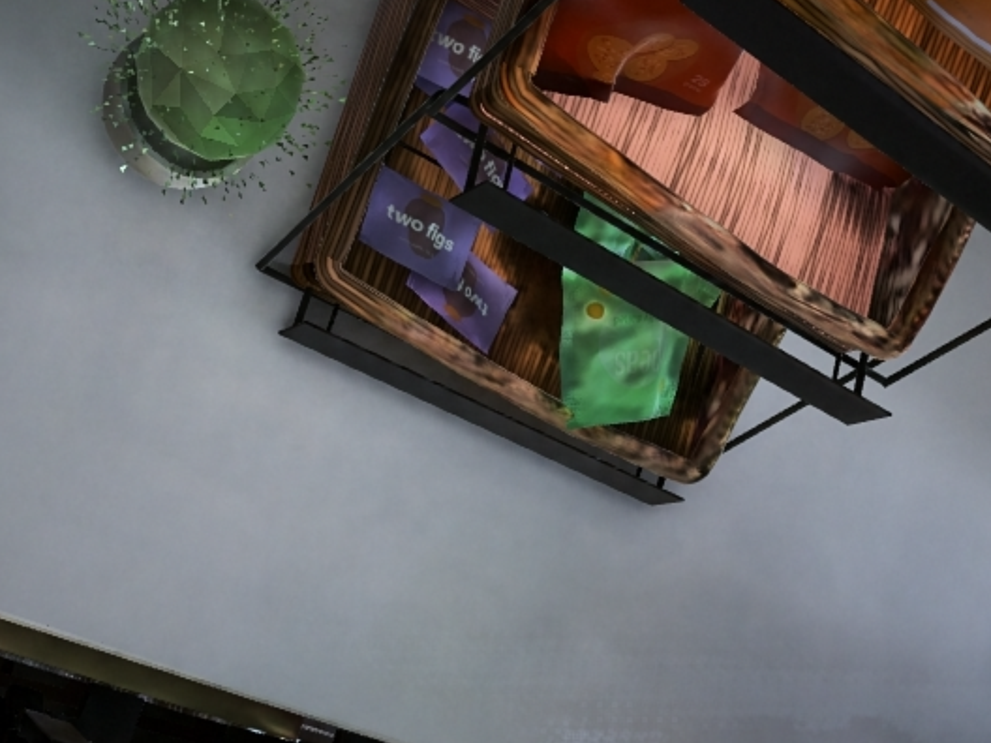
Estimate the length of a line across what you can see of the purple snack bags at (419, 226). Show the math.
Real size ≈ 4.6 cm
Opposite edges: (400, 264), (437, 194)
Size in the image = √((437 - 400)² + (264 - 194)²) = 79 px
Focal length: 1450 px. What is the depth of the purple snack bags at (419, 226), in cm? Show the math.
Distance = focal length × real size / size in the image = 1450 × 4.6 / 79 = 84.4 cm
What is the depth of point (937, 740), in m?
1.078
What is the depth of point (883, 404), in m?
1.078
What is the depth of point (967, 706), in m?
1.099
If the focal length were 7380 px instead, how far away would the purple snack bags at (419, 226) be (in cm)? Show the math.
Distance = focal length × real size / size in the image = 7380 × 4.6 / 79 = 429.7 cm
